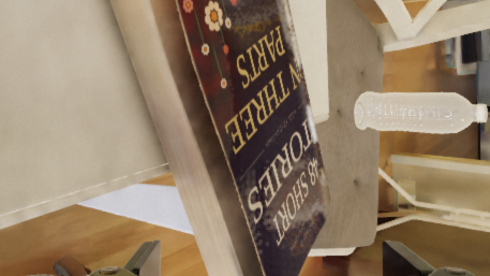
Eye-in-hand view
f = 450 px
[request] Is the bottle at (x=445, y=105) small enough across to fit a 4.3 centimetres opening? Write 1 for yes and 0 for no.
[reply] 0
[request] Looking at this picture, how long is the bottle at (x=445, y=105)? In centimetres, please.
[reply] 17.9 centimetres
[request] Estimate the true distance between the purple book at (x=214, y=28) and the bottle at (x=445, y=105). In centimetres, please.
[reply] 56.5 centimetres
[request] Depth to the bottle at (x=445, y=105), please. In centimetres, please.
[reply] 66.0 centimetres
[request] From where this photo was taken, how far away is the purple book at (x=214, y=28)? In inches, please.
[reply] 7.5 inches
